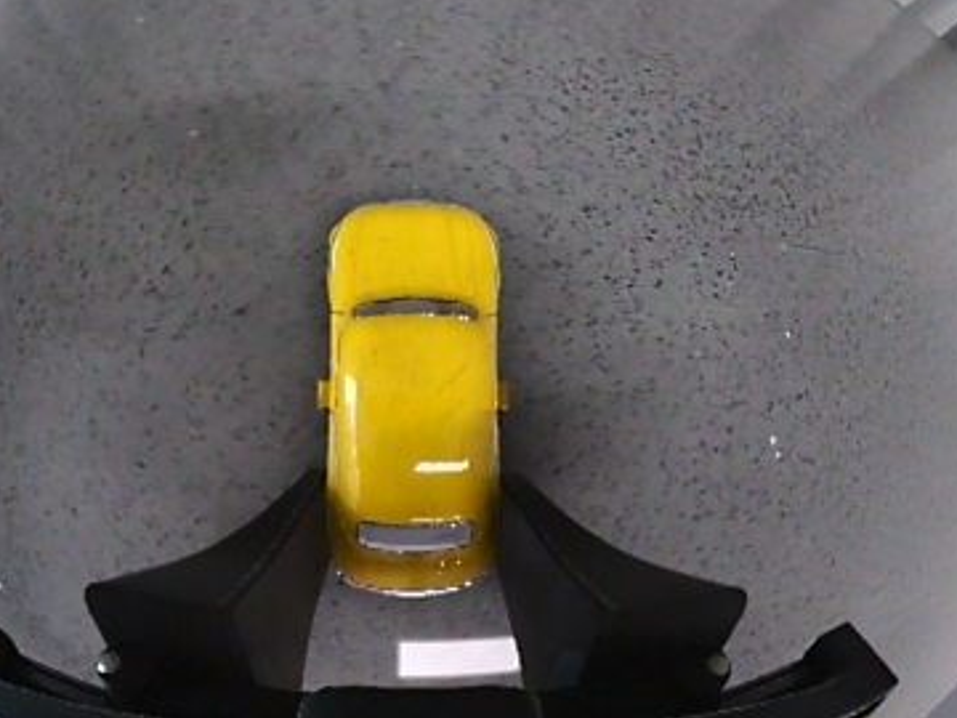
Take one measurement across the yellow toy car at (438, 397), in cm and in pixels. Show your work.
Actual span ≈ 4.6 cm
Opposite edges: (319, 397), (507, 397)
Span in the image = 507 - 319 = 188 px
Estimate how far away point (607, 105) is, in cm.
16.1
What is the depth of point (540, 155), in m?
0.15
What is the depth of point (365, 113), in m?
0.15
